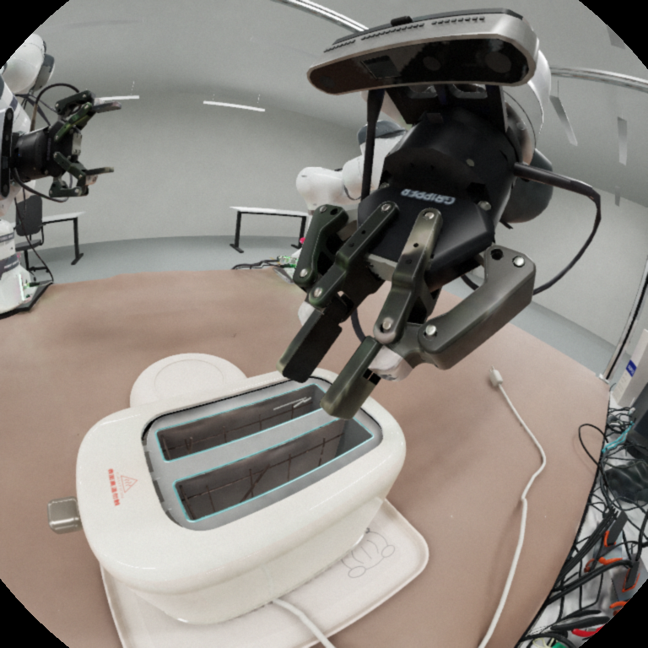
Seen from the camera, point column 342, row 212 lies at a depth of 16.0 cm.
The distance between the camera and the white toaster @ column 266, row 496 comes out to 12.9 cm.
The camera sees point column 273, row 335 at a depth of 61.3 cm.
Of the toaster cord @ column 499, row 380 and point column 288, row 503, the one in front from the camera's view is point column 288, row 503.
